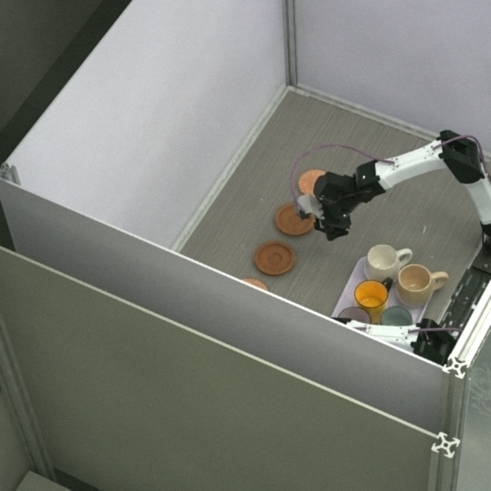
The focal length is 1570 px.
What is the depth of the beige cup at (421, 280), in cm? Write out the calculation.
Actual size ≈ 10.3 cm
Opposite edges: (414, 306), (425, 267)
Size in pixels = √((425 - 414)² + (306 - 267)²) = 41 px
Depth = focal length · actual size / size in pixels = 1570 · 10.3 / 41 = 394.4 cm
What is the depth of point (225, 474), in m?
3.44
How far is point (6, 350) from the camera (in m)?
3.48
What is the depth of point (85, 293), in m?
3.09
